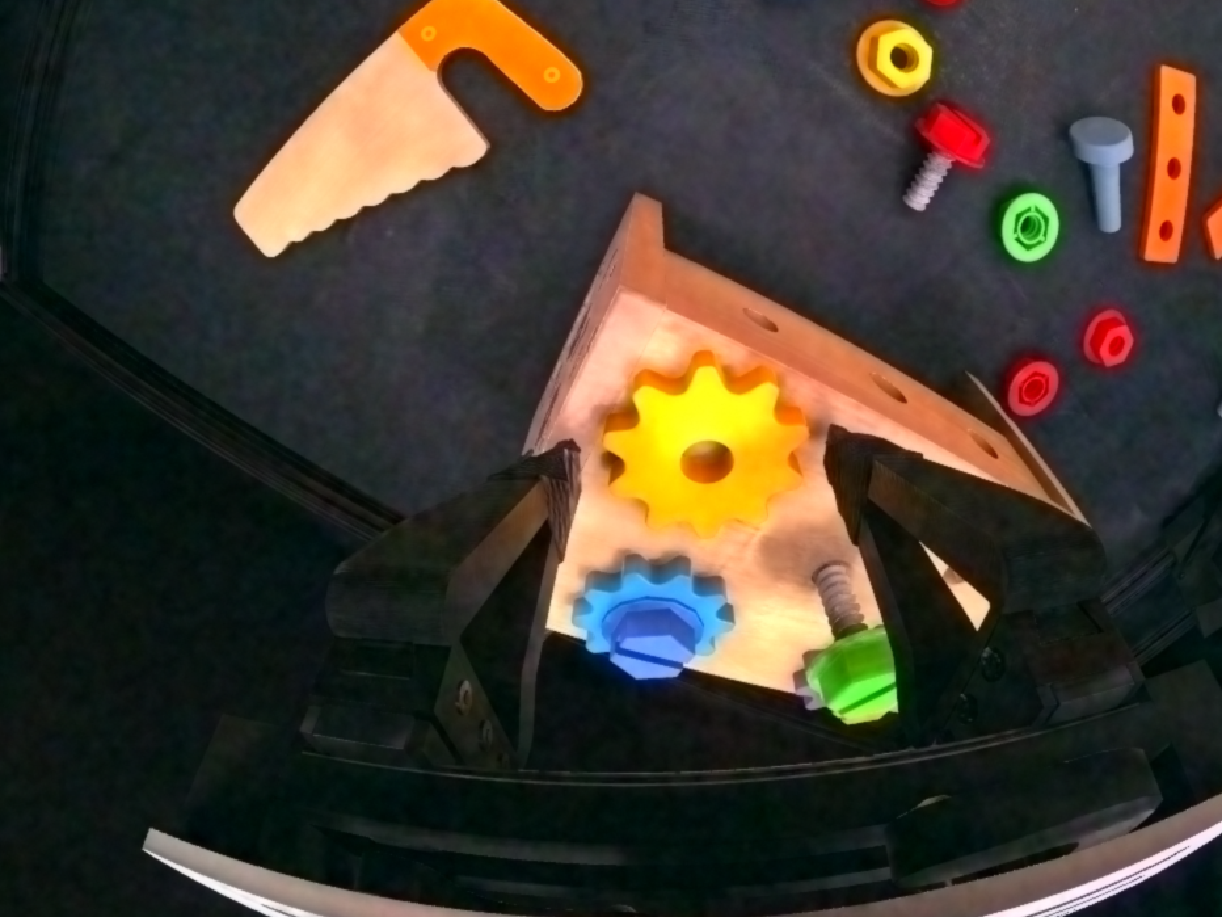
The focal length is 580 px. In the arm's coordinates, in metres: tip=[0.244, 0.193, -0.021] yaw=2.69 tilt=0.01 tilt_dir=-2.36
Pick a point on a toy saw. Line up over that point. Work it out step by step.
Toy saw: at (348, 147)
Where the gripper would land: (700, 432)
Offset right in the image ~ -0.142 m
Offset up in the image ~ 0.080 m
Image right, in the arm's axes = (cos(yaw), sin(yaw)) = (cos(2.69), sin(2.69)) = (-0.900, 0.436)
Image up, in the arm's axes = (-sin(yaw), cos(yaw)) = (-0.436, -0.900)
Move = offset right * image right + offset up * image up = -0.142 * (-0.900, 0.436) + 0.080 * (-0.436, -0.900) = (0.093, -0.134) m
New position = tip + move = (0.244, 0.193) + (0.093, -0.134) = (0.337, 0.059) m
Distance to move = sqrt(0.093**2 + (-0.134)**2) = 0.163 m
Lined up already (within 0.02 m)? 0.163 >= 0.02, so no
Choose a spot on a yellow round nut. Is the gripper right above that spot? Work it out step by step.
Yellow round nut: at (893, 37)
Where the gripper would land: (700, 432)
Offset right in the image ~ 0.089 m
Offset up in the image ~ 0.110 m
Image right, in the arm's axes = (cos(yaw), sin(yaw)) = (cos(2.69), sin(2.69)) = (-0.900, 0.436)
Image up, in the arm's axes = (-sin(yaw), cos(yaw)) = (-0.436, -0.900)
Move = offset right * image right + offset up * image up = 0.089 * (-0.900, 0.436) + 0.110 * (-0.436, -0.900) = (-0.128, -0.060) m
New position = tip + move = (0.244, 0.193) + (-0.128, -0.060) = (0.116, 0.133) m
Distance to move = sqrt((-0.128)**2 + (-0.060)**2) = 0.141 m
Lined up (within 0.02 m)? 0.141 >= 0.02, so no
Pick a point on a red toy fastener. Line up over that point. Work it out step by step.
Red toy fastener: at (1109, 328)
Where the gripper would land: (700, 432)
Offset right in the image ~ 0.237 m
Offset up in the image ~ -0.016 m (as if seen from straight overhead; perspective puts the point's pixel above the landing spot)
Image right, in the arm's axes = (cos(yaw), sin(yaw)) = (cos(2.69), sin(2.69)) = (-0.900, 0.436)
Image up, in the arm's axes = (-sin(yaw), cos(yaw)) = (-0.436, -0.900)
Move = offset right * image right + offset up * image up = 0.237 * (-0.900, 0.436) + (-0.016) * (-0.436, -0.900) = (-0.206, 0.118) m
New position = tip + move = (0.244, 0.193) + (-0.206, 0.118) = (0.038, 0.311) m
Distance to move = sqrt((-0.206)**2 + 0.118**2) = 0.237 m
Lined up already (within 0.02 m)? 0.237 >= 0.02, so no
